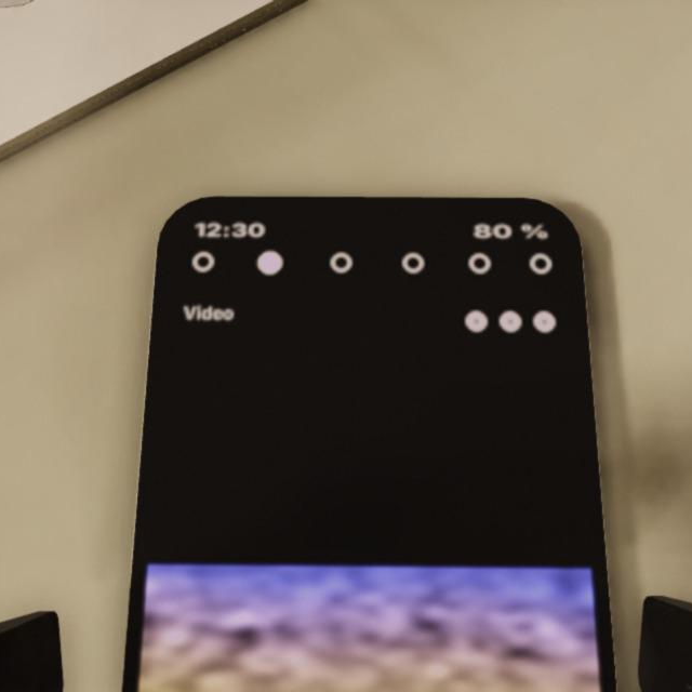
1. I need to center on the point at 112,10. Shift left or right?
left
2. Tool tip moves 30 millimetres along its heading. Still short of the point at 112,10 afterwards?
yes
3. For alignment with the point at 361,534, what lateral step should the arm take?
right 2 millimetres
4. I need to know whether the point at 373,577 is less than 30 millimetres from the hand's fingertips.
yes
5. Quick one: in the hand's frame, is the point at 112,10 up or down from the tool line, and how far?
up 103 millimetres
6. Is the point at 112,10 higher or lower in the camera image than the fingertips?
higher
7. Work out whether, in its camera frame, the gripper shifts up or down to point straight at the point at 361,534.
up
